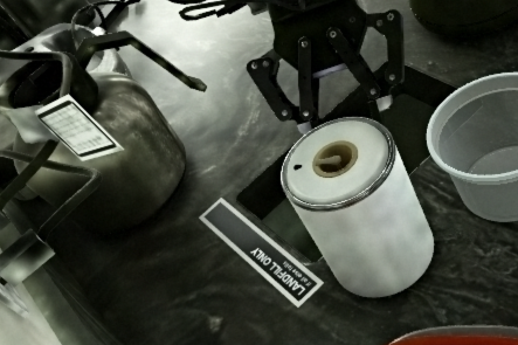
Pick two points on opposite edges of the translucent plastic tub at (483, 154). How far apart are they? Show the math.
True size ≈ 12.6 cm
Edges: (483, 218), (510, 72)
Apparent size = √((510 - 483)² + (218 - 72)²) = 148 px
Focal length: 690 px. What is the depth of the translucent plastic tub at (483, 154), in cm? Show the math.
Distance = focal length × true size / apparent size = 690 × 12.6 / 148 = 58.7 cm
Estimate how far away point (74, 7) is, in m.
1.06
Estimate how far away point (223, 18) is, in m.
0.96
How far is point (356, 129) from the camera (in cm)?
53.7
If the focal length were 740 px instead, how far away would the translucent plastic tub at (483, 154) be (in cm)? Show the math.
Distance = focal length × true size / apparent size = 740 × 12.6 / 148 = 63.0 cm
